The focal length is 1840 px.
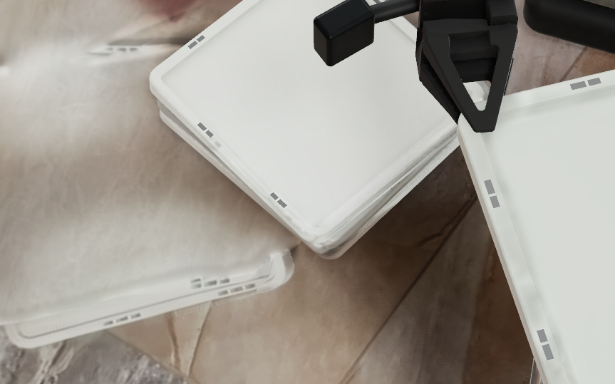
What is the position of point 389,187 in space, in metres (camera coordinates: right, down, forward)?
(0.088, -0.005, 1.969)

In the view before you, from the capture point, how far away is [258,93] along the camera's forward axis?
2.01m

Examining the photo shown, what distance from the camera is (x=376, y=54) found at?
203.5 centimetres

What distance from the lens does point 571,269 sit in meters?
1.25

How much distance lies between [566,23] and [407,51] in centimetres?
17.9

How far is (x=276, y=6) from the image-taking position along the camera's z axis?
6.778 ft

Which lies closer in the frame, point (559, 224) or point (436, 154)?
point (559, 224)

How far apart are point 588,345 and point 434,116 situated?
0.80 m

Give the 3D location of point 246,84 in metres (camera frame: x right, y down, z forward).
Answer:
(-0.067, -0.118, 2.018)

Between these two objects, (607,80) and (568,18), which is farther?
(568,18)

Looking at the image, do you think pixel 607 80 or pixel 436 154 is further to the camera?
pixel 436 154

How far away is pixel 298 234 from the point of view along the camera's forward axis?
194.3 centimetres

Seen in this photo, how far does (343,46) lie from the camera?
1339mm

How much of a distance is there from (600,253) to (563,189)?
0.176ft

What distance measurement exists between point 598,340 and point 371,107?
31.92 inches

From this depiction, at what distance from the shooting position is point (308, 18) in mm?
2058

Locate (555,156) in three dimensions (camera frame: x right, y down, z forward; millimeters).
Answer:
(174, -25, 1290)

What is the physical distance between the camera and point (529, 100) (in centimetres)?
130.6

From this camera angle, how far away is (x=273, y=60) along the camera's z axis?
2.03 meters

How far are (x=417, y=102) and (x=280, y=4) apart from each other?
0.20 metres

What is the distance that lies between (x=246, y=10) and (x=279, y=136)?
0.540ft
